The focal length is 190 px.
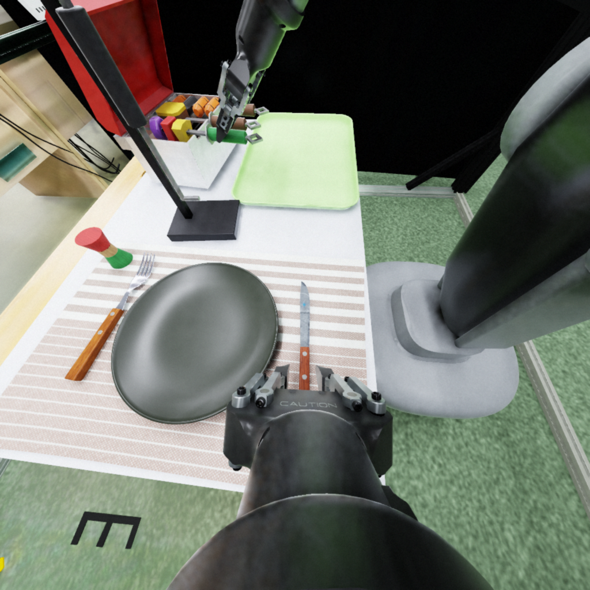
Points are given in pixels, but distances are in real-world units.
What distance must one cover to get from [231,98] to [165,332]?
37.9 centimetres

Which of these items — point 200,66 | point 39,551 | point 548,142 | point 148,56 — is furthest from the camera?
point 200,66

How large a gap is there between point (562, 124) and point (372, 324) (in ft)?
1.696

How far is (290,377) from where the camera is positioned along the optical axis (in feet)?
0.778

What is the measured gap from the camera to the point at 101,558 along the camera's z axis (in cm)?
58.7

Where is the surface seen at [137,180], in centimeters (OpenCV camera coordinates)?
(-38.9, -28.4, 45.9)

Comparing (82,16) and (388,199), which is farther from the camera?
(388,199)

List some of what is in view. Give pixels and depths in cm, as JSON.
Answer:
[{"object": "fork", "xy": [78, 371], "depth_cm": 23.2}, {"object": "green-handled utensil", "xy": [234, 137], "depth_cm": 33.0}, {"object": "hourglass-shaped block", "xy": [95, 238], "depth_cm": 26.8}, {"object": "light green tray", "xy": [297, 150], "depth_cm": 46.9}, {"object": "steak knife", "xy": [306, 349], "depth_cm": 24.3}, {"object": "round dark plate", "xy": [161, 360], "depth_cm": 24.0}]

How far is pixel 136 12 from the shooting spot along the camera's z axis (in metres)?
0.324

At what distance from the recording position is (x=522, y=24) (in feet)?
2.541

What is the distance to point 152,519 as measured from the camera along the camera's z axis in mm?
623

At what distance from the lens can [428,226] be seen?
117.6 centimetres

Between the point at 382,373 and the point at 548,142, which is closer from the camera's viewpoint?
the point at 548,142

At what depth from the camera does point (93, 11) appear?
0.802ft

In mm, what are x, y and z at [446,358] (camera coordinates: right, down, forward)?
(450, 188, 554)

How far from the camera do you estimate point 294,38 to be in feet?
2.877

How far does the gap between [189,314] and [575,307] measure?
0.552 meters

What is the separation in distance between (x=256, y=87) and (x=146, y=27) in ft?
0.933
